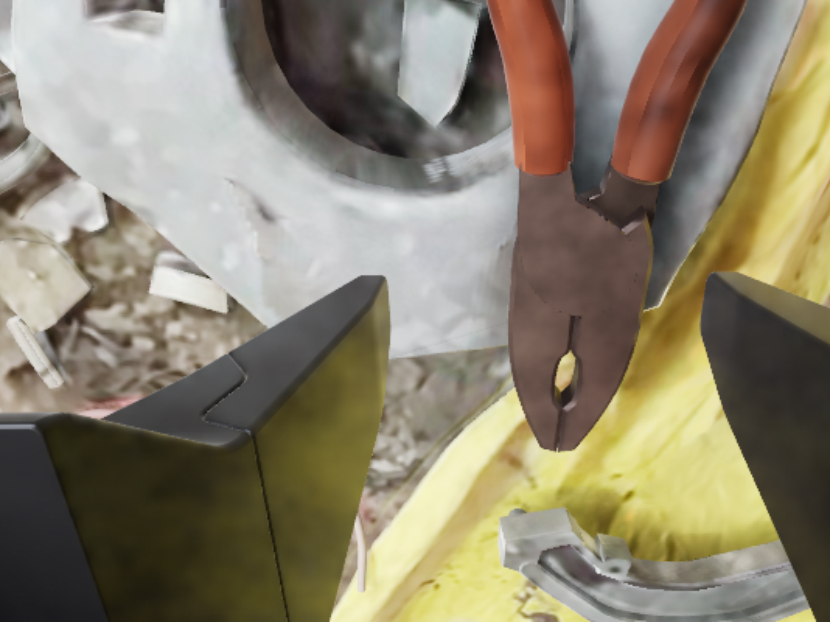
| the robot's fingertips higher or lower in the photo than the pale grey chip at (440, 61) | lower |
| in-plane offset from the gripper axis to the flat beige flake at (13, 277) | 16 cm to the left, 5 cm down |
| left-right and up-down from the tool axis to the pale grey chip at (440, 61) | 2 cm to the left, 2 cm up |
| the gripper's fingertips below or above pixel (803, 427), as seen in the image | above |
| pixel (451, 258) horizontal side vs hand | left |
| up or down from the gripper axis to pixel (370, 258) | down |
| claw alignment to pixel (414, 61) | 3 cm to the left, 2 cm up |
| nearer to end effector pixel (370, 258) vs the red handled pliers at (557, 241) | the red handled pliers |
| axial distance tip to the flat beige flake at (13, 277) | 11 cm |
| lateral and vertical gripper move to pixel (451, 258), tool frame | 2 cm to the left, 2 cm down |
